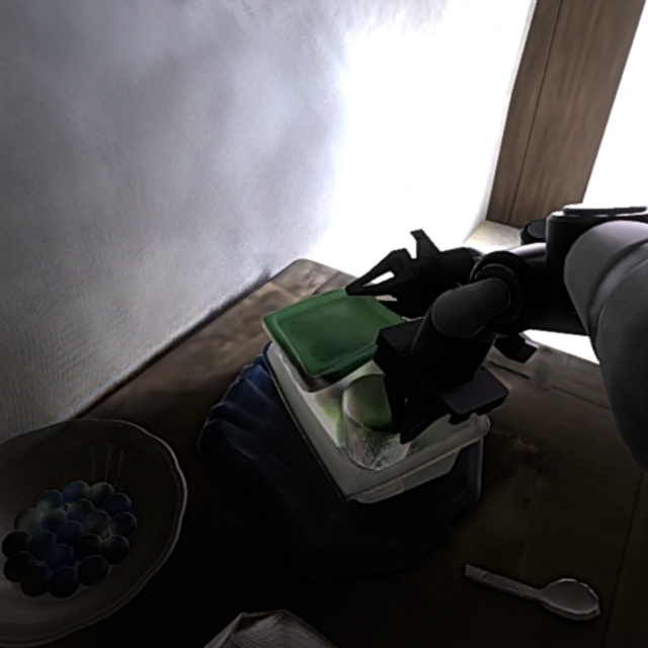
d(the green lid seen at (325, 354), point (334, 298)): 9.9 cm
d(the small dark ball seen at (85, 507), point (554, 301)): 41.9 cm
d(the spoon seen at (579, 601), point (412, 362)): 24.0 cm
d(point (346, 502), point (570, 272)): 33.6 cm
